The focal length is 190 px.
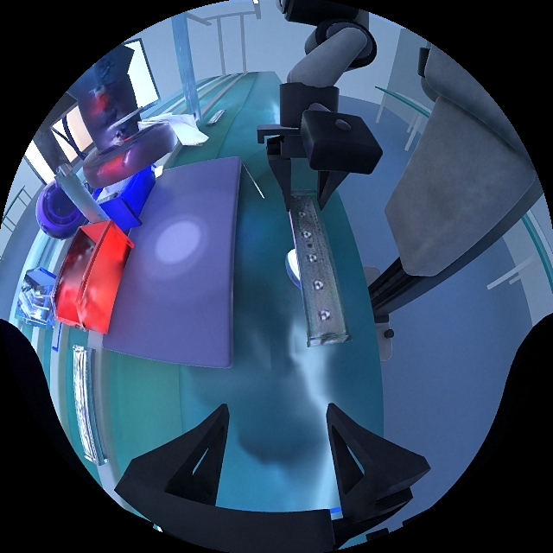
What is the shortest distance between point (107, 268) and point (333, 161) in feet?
1.001

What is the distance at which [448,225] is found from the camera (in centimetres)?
17.5

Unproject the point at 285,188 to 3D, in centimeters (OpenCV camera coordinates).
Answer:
(0.9, -9.0, 18.5)

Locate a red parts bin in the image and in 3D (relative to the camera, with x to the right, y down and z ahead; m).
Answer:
[111, 247], at (-0.246, -0.043, 0.211)

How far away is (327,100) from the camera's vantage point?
112mm

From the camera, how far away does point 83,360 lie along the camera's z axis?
15.6 cm

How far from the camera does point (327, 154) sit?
8.5cm

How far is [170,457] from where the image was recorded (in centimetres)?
4.2

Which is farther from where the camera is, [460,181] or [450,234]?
[450,234]

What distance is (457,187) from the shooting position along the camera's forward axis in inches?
5.68

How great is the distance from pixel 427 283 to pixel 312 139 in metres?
0.495

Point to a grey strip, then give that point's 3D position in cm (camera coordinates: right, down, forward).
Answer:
(322,295), at (4.3, 1.7, 17.4)

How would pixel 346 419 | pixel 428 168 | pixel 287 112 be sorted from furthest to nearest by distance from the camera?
pixel 428 168, pixel 287 112, pixel 346 419

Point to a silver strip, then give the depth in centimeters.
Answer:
(83, 373), 14.7 centimeters

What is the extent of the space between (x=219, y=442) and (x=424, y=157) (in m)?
0.396

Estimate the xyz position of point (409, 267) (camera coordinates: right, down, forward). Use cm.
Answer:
(22.6, -1.5, 27.3)

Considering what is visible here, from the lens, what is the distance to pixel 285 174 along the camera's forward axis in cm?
16.6

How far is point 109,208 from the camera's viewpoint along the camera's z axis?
225 mm

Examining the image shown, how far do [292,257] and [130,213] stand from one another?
279 mm

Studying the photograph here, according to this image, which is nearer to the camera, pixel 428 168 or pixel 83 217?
pixel 428 168
